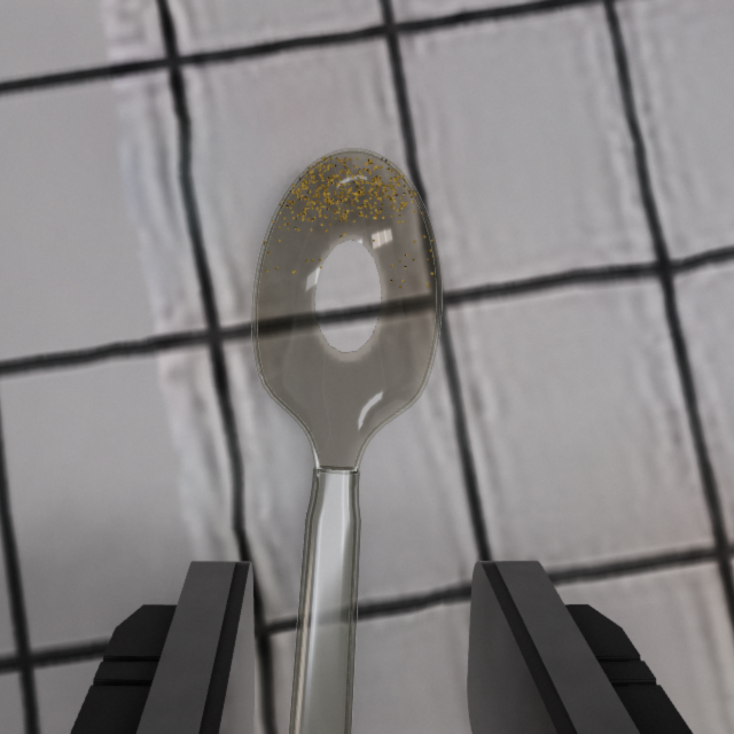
Which way should I jog the tool to line it up with the grey spoon, left or right? Tell me briefly.

Pretty sure it's right.

up or down in the picture so the gripper points at the grey spoon
Tell me briefly.

Move the hand up.

Find the depth of the grey spoon. Roughly is fine. Tell me briefly.

15 cm from the camera.

How much does the wrist need to advance for the fingertips to be even with the spot at (282, 674)? Roughly is fine. Tell me briefly.

That'd be 4 cm.

How far ahead of your fingertips is the spot at (549, 471), counting only the way the gripper faces? Roughly is fine. Tell me briefly.

5 cm or so.

